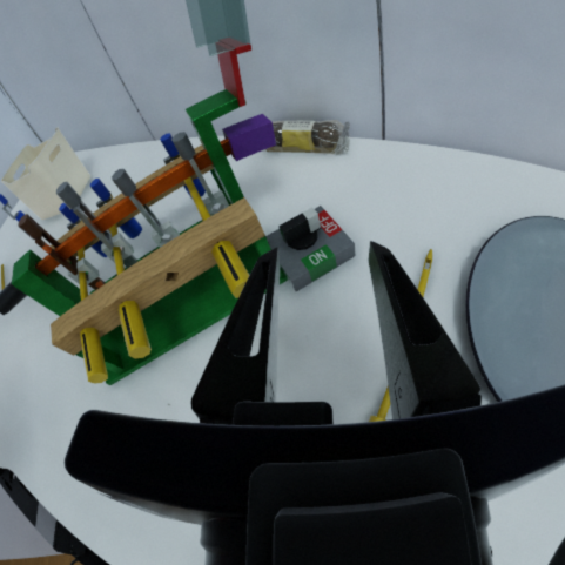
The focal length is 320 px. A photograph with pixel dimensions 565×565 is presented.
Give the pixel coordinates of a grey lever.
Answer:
(69,200)

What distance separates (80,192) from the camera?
1.595 ft

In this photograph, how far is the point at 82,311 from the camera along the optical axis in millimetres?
224

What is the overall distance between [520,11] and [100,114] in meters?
0.666

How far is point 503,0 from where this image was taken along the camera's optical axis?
16.7 cm

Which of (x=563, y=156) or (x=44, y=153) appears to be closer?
(x=563, y=156)

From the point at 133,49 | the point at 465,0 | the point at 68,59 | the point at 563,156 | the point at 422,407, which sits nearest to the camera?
the point at 422,407

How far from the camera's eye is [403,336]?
7.8 cm

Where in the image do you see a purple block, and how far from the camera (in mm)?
[249,143], 247 mm

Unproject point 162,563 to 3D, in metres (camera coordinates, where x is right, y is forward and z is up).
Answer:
(-0.114, 0.201, -0.255)

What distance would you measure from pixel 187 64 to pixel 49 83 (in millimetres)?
347

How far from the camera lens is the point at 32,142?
586mm

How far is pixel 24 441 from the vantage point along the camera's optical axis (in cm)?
28.6

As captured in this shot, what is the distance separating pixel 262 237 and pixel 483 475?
231mm

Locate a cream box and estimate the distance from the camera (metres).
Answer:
(37, 160), 0.376 metres

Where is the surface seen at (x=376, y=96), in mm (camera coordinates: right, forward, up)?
(111, 331, 224)

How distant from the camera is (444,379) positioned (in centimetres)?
6.5

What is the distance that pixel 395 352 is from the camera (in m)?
0.084

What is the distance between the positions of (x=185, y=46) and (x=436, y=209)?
1.254 feet

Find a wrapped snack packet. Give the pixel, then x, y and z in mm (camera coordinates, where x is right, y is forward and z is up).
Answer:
(327, 139), at (54, 369, 178)

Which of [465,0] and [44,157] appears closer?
[465,0]
